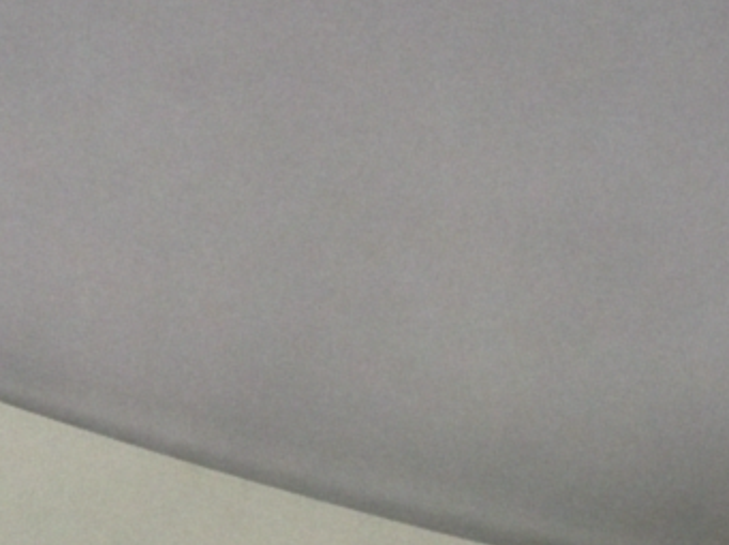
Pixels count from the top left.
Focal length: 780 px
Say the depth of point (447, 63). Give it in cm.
27.7 cm
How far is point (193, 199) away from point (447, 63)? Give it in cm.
13.7 cm
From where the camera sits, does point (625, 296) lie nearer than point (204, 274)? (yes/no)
yes
